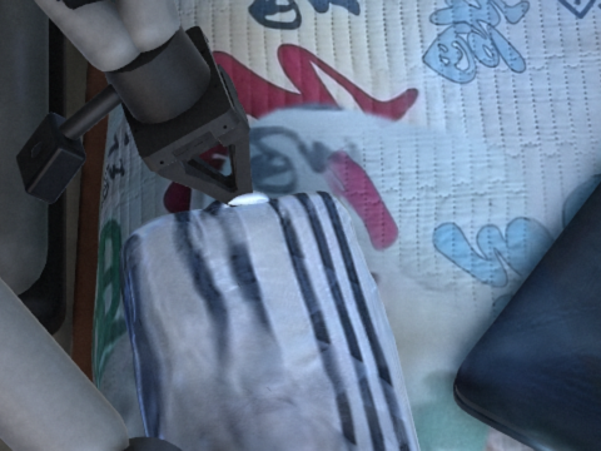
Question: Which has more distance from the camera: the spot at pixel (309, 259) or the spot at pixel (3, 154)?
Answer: the spot at pixel (3, 154)

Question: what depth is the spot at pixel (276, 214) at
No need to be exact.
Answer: roughly 2.0 m

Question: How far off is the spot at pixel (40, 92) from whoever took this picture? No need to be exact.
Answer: roughly 2.4 m

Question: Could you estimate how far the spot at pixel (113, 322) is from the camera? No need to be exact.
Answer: roughly 2.1 m

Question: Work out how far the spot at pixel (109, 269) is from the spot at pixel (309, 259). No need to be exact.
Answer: roughly 0.2 m

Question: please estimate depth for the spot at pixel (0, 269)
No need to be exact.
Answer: roughly 2.4 m

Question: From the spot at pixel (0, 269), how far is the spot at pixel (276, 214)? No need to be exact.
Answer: roughly 0.4 m

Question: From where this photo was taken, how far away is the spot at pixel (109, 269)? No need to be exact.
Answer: roughly 2.1 m

